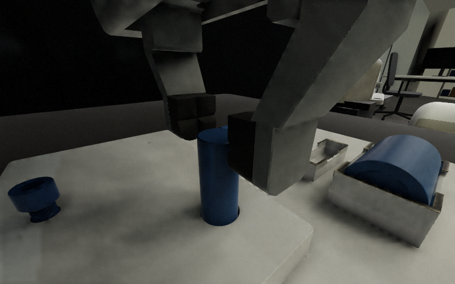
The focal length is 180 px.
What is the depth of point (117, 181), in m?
0.096
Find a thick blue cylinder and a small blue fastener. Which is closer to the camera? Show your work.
Thick blue cylinder: at (417, 157), depth ≈ 8.7 cm
Small blue fastener: at (34, 199), depth ≈ 6.7 cm
Comparison: 6.7 < 8.7
Closer: small blue fastener
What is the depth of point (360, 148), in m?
0.171
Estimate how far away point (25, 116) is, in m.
0.296
